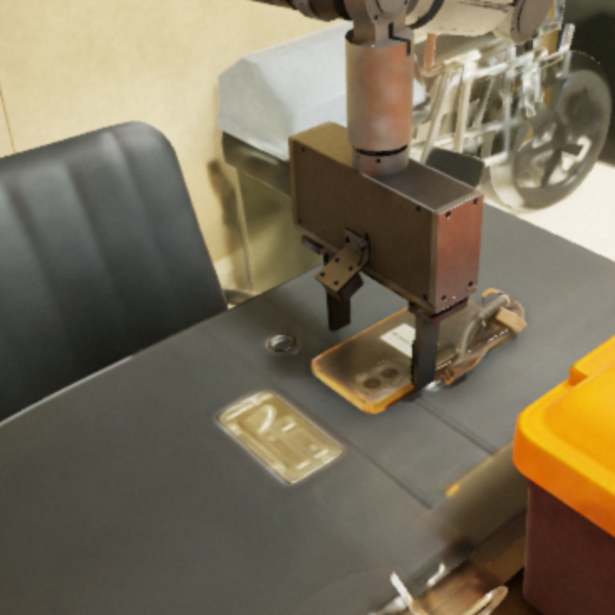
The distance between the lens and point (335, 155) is 715 millimetres.
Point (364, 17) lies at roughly 618 millimetres from the camera.
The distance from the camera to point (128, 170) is 1121 millimetres.
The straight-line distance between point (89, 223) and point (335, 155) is 476 millimetres.
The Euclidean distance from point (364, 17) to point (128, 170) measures 561 millimetres.
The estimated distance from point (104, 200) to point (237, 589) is 594 millimetres.
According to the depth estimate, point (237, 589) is 642 millimetres from the camera.
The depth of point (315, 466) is 720 millimetres.
